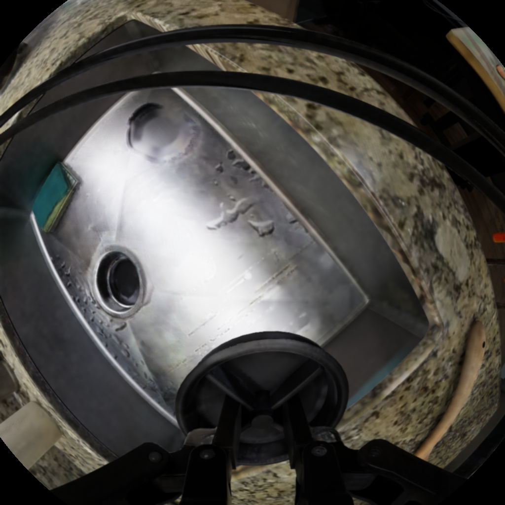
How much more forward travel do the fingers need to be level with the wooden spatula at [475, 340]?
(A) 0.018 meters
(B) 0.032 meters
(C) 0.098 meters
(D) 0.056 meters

A

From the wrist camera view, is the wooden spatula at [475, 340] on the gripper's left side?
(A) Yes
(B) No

B

